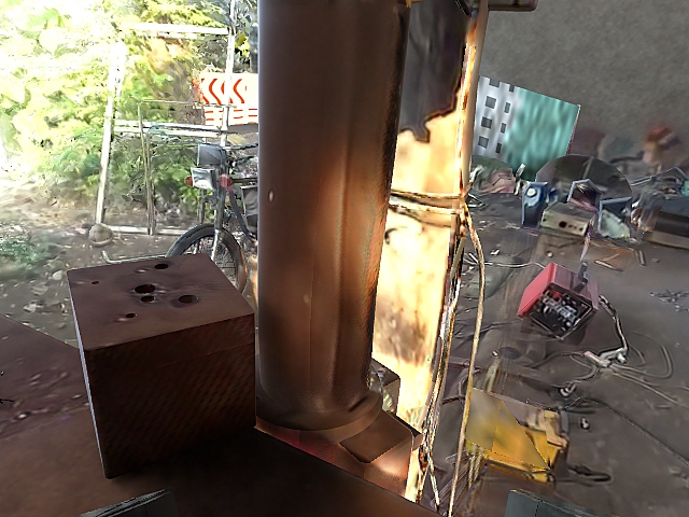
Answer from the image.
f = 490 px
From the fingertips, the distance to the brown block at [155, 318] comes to 0.106 m.
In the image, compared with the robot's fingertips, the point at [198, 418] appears higher.
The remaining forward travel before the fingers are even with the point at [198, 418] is 0.070 m.
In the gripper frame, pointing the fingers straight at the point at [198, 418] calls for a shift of 0.061 m left and 0.041 m down.
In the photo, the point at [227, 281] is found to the left of the gripper.
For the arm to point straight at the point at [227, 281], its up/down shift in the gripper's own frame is 0.003 m up.
